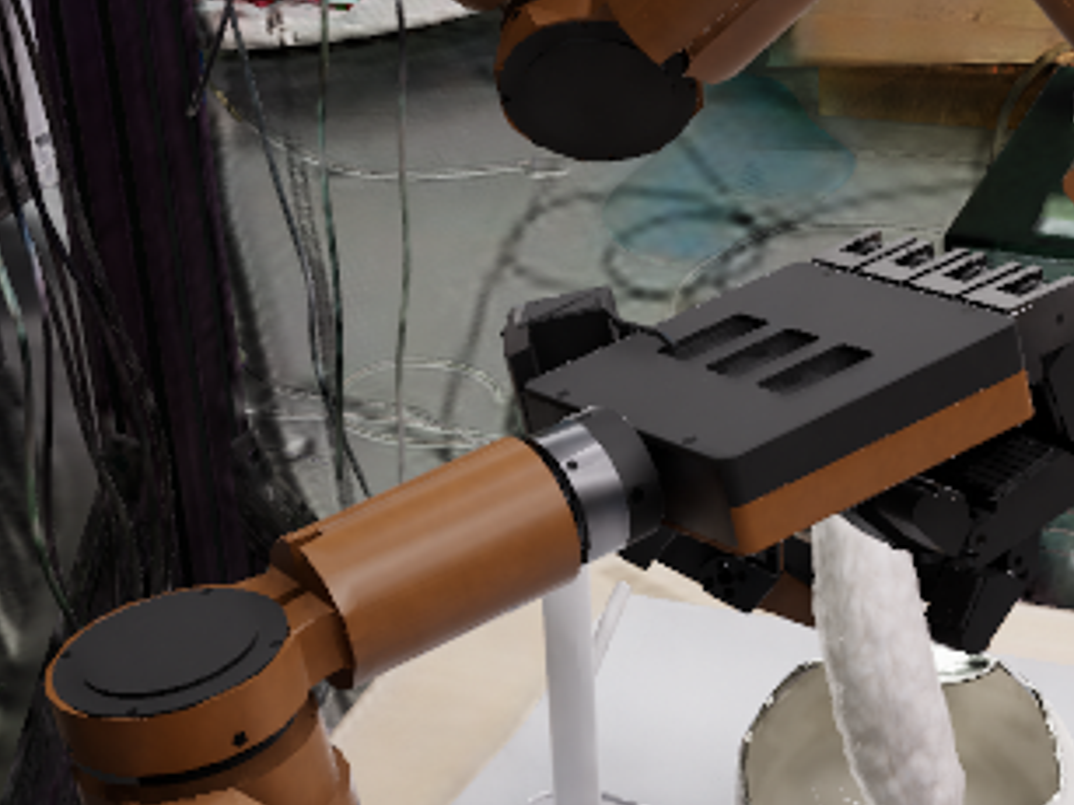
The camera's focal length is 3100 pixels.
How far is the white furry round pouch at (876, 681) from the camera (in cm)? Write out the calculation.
Actual size ≈ 3.8 cm
Endpoints: (831, 692), (937, 668)
Size in pixels = √((937 − 831)² + (692 − 668)²) = 109 px
Depth = focal length × actual size ÷ size in pixels = 3100 × 3.8 ÷ 109 = 108.1 cm
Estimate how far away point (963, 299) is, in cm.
100.2
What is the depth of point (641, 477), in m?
0.970
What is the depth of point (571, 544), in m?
0.959
